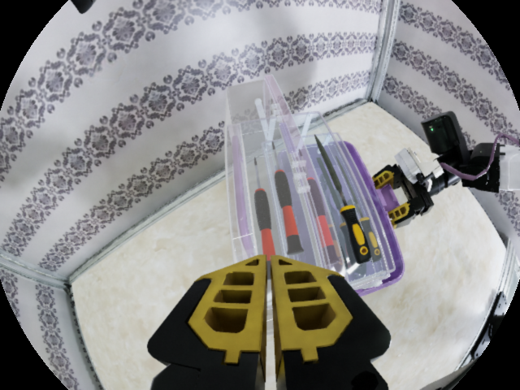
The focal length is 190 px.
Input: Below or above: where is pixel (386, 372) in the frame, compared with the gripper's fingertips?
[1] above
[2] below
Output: [2] below
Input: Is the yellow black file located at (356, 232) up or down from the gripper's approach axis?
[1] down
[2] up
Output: [1] down
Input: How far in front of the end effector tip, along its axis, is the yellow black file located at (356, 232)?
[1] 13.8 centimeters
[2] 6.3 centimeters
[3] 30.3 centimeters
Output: [2] 6.3 centimeters
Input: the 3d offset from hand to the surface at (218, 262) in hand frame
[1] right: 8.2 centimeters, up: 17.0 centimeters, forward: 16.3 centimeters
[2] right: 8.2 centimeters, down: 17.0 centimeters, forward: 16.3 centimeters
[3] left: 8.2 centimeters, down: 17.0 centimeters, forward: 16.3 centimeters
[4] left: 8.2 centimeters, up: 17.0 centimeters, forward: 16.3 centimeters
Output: [3] left: 8.2 centimeters, down: 17.0 centimeters, forward: 16.3 centimeters
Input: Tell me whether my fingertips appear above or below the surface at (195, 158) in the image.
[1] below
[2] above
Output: [1] below
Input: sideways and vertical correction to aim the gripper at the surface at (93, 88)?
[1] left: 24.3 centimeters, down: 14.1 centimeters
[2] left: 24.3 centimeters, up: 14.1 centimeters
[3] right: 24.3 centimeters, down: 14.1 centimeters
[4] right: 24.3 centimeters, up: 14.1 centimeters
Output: [2] left: 24.3 centimeters, up: 14.1 centimeters
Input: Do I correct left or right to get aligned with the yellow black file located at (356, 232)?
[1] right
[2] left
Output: [1] right
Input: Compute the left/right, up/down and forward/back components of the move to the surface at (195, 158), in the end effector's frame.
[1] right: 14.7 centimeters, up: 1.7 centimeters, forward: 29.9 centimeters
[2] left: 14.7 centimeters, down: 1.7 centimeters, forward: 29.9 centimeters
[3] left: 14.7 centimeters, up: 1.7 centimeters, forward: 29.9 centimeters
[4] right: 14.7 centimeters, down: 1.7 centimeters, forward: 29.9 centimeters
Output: [2] left: 14.7 centimeters, down: 1.7 centimeters, forward: 29.9 centimeters
